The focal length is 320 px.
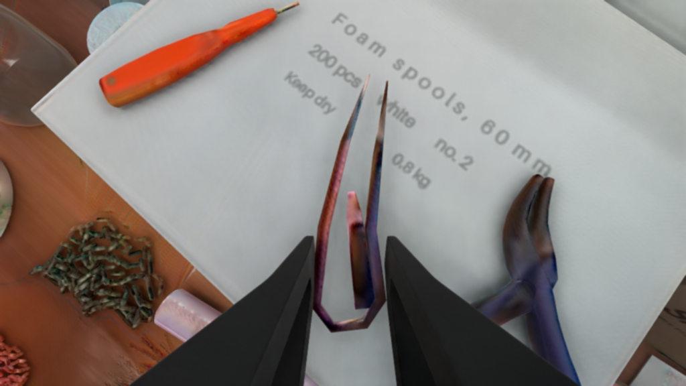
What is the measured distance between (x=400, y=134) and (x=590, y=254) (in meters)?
0.10

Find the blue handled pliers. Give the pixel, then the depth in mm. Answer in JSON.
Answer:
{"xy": [530, 275], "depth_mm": 140}

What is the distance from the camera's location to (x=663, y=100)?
0.17m

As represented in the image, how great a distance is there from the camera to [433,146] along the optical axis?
16.1 cm

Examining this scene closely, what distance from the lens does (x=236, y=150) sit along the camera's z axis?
0.528 feet

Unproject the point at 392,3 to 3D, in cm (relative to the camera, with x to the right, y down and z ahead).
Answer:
(2.7, -10.3, 17.5)

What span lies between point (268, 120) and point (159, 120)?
55 millimetres

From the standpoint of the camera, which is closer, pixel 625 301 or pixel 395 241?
pixel 395 241

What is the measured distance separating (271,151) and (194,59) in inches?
2.37

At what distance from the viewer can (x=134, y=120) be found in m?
0.16

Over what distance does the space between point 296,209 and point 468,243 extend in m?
0.08

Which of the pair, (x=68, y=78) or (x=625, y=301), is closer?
(x=625, y=301)

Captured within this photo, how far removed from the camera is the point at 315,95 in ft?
0.55

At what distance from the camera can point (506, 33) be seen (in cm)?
17.2

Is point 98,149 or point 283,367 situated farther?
point 98,149

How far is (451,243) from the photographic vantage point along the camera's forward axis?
0.500 ft

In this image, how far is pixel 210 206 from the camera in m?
0.16

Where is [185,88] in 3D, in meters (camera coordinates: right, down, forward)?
(-0.081, -0.054, 0.167)
